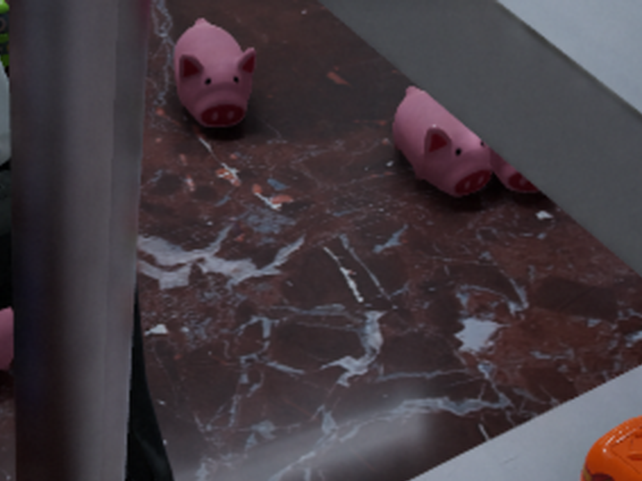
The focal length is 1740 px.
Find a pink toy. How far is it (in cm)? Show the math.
Pixel: (212, 89)
Edges: (215, 27), (215, 126)
Span in the image = 126 - 27 = 99 px
Actual span ~ 4.3 cm
Distance from the camera = focal length * actual span / span in the image = 1740 * 4.3 / 99 = 75.6 cm
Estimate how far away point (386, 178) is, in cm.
70.2
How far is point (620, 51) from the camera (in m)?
0.165
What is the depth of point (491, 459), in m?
0.515
